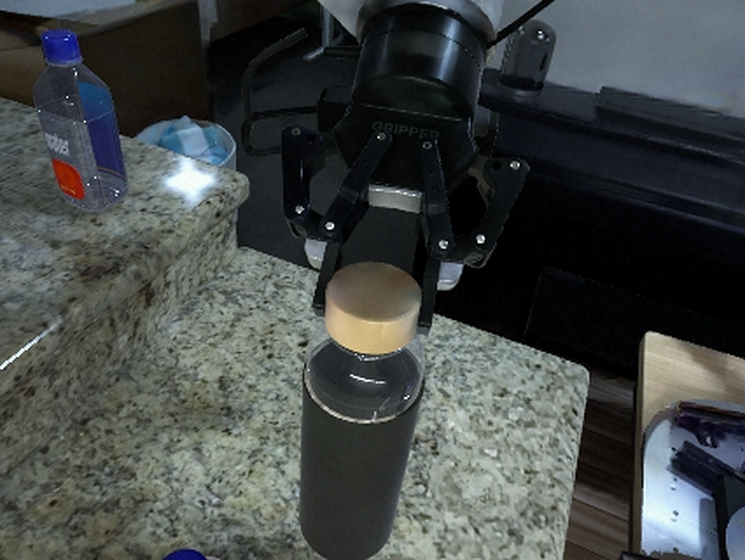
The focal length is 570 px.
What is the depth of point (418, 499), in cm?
53.3
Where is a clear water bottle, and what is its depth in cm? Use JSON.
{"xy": [86, 126], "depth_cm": 56.5}
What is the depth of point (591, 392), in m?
1.889
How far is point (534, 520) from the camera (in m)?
0.528
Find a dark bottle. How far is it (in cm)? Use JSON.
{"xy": [371, 452], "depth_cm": 32.3}
